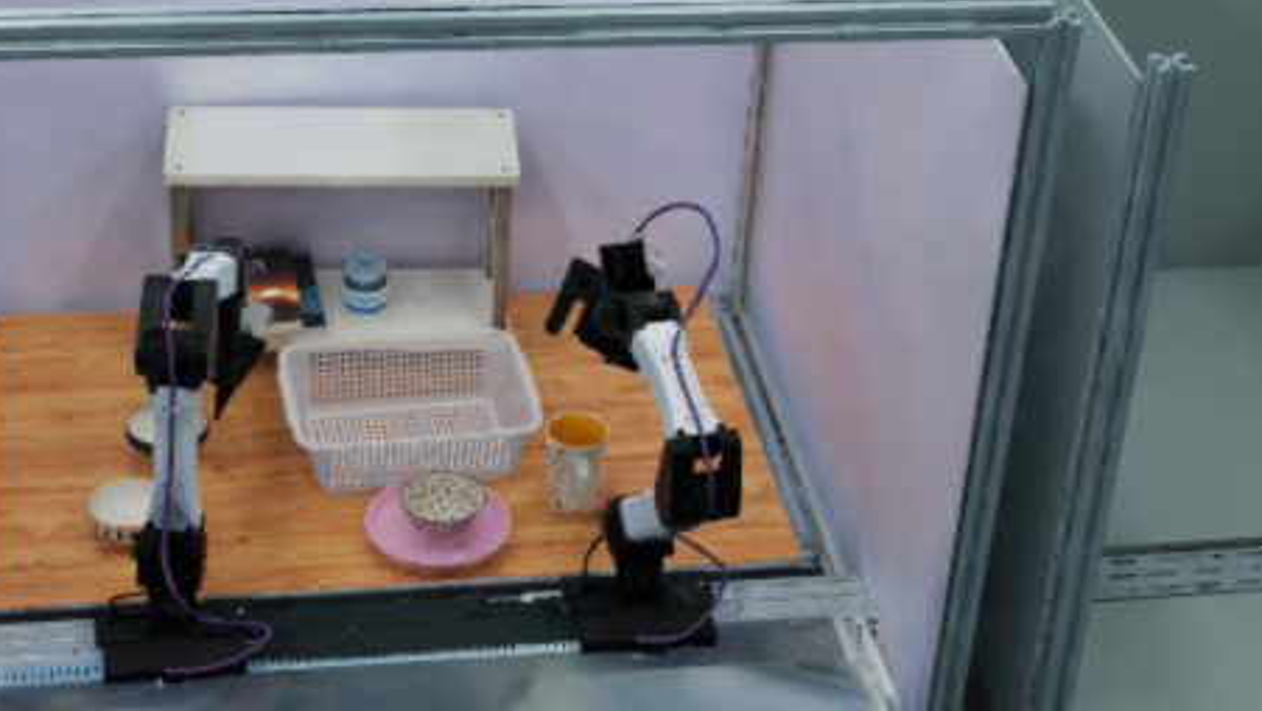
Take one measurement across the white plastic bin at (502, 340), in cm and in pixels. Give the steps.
True size ~ 35.6 cm
Opposite edges: (286, 419), (539, 397)
Size in the image = sqrt((539 - 286)**2 + (419 - 397)**2) = 254 px
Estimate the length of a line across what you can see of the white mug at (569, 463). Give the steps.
True size ~ 7.6 cm
Opposite edges: (548, 463), (603, 463)
Size in the image = 603 - 548 = 55 px
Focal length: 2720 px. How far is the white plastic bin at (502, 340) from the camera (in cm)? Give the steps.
Distance from the camera = focal length * true size / size in the image = 2720 * 35.6 / 254 = 381.2 cm
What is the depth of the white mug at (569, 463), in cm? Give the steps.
Distance from the camera = focal length * true size / size in the image = 2720 * 7.6 / 55 = 375.9 cm
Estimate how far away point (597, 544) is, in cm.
360.6
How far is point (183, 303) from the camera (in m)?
3.37
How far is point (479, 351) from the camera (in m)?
4.12
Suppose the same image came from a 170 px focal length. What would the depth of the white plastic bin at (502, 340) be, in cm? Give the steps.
Distance from the camera = focal length * true size / size in the image = 170 * 35.6 / 254 = 23.8 cm
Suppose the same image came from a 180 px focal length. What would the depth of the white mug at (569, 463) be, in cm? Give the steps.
Distance from the camera = focal length * true size / size in the image = 180 * 7.6 / 55 = 24.9 cm
